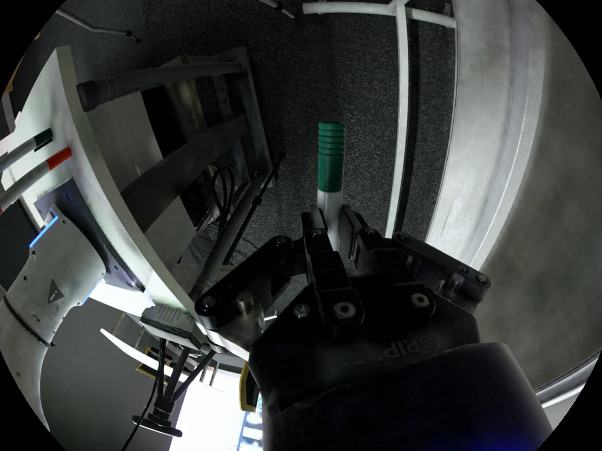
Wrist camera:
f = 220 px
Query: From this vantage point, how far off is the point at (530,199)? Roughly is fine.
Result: approx. 13 inches
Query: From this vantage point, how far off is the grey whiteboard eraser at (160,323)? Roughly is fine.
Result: approx. 14 inches
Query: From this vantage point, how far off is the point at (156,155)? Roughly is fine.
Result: approx. 18 inches
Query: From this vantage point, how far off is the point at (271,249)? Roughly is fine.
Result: approx. 4 inches
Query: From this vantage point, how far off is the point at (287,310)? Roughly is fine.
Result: approx. 3 inches
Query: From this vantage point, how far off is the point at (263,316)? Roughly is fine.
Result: approx. 3 inches
